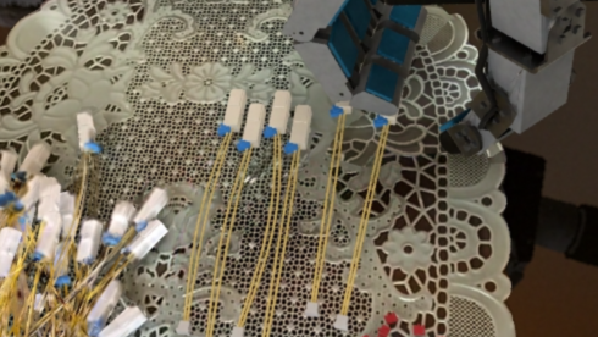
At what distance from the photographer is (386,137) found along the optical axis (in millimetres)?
458

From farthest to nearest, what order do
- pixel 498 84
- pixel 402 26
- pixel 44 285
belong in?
pixel 402 26 → pixel 44 285 → pixel 498 84

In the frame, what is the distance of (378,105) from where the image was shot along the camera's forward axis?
457mm

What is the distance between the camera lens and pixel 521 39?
320 mm

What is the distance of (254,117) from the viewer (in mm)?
474

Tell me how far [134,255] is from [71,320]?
0.05m

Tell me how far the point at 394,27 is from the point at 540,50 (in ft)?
0.59

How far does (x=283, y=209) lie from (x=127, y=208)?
0.10m

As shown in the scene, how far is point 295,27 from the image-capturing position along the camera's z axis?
0.41 meters

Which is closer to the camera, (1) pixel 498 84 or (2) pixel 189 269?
(1) pixel 498 84

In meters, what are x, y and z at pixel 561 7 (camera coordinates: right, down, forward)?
(0.105, -0.065, 0.290)

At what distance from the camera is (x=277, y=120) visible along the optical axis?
1.550 ft

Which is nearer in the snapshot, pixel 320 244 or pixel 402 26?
pixel 320 244

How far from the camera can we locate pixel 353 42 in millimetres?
446

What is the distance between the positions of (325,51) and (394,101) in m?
0.06

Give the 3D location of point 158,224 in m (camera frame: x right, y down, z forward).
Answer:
(-0.088, 0.035, 0.434)

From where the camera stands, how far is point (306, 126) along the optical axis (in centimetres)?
46.7
